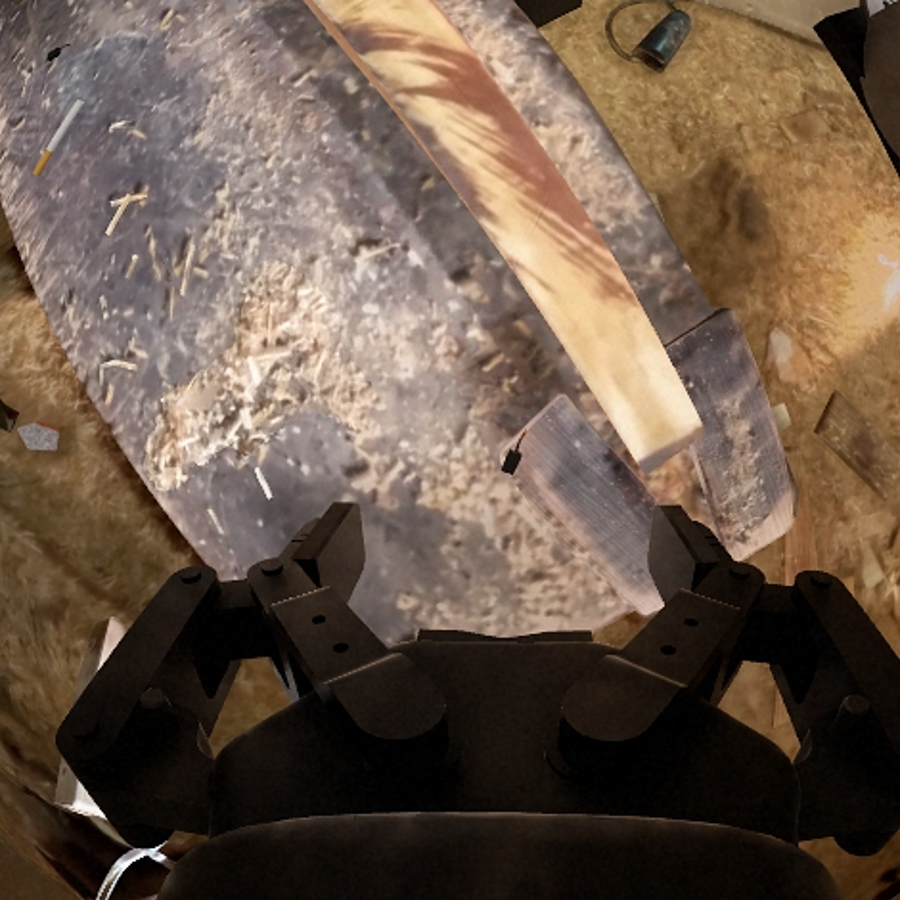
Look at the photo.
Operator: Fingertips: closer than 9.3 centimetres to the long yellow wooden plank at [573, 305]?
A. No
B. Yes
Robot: A
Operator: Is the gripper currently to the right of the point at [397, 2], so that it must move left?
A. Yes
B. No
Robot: A
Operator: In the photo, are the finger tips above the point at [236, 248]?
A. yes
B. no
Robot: B
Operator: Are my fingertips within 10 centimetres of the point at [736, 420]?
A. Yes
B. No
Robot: B
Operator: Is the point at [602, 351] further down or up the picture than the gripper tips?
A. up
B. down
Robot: A
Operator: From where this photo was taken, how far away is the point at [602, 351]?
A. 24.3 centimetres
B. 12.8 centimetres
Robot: A
